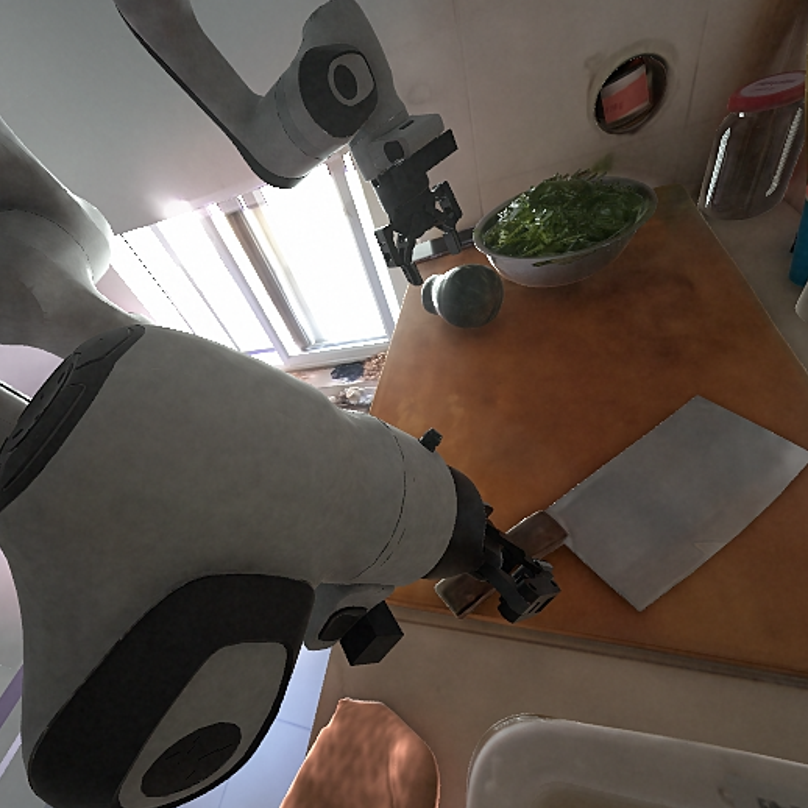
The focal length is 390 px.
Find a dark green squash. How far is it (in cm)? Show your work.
Pixel: (445, 295)
Endpoints: (421, 296), (503, 296)
Size in pixels = 503 - 421 = 82 px
Actual size ≈ 13.1 cm
Depth = focal length × actual size / size in pixels = 390 × 13.1 / 82 = 62.3 cm
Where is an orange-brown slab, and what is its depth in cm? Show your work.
Pixel: (345, 800)
Endpoints: (295, 777), (439, 798)
Size in pixels = √((439 - 295)² + (798 - 777)²) = 146 px
Actual size ≈ 10.5 cm
Depth = focal length × actual size / size in pixels = 390 × 10.5 / 146 = 28.0 cm
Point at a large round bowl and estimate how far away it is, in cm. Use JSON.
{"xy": [510, 270], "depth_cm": 60.0}
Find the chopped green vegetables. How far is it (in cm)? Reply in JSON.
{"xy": [563, 214], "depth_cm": 55.6}
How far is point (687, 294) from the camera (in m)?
0.510
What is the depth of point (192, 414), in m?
0.113
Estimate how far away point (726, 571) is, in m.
0.307
